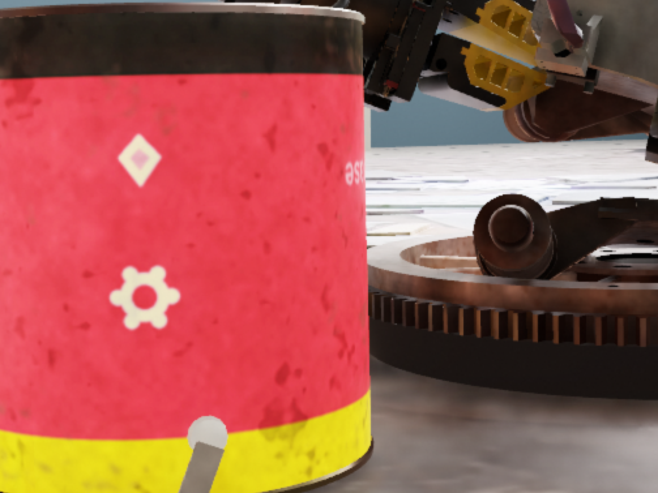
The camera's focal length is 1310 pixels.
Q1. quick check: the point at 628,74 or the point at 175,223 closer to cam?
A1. The point at 175,223.

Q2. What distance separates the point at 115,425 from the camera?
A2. ~41.8 cm.

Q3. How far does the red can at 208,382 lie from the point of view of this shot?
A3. ~41.9 cm.

